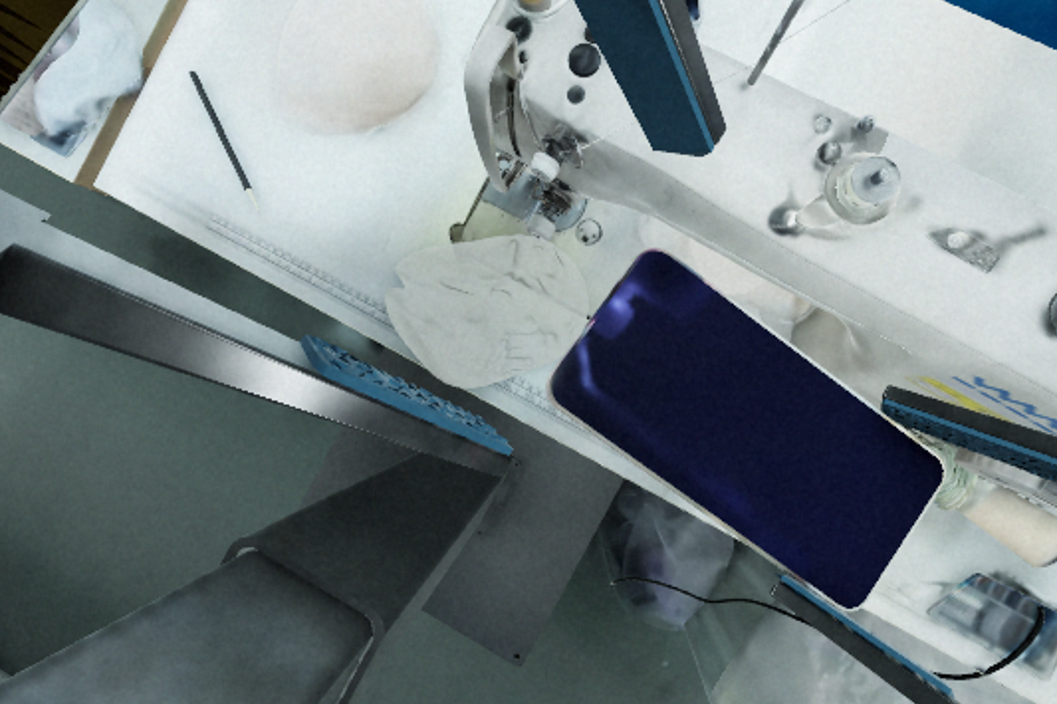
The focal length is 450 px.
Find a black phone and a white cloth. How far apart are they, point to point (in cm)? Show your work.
Black phone: pixel (804, 474), depth ≈ 17.9 cm
White cloth: pixel (116, 52), depth ≈ 46.7 cm
Gap across the image ≈ 66.8 cm
Depth gap = 46.7 − 17.9 = 28.8 cm
Distance = √(gap across the image² + depth gap²) = √(66.8² + 28.8²) = 72.7 cm
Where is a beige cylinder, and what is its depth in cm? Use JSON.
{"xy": [1010, 518], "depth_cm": 32.4}
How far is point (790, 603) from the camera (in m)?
0.168
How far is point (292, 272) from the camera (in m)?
0.463
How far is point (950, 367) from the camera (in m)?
0.241
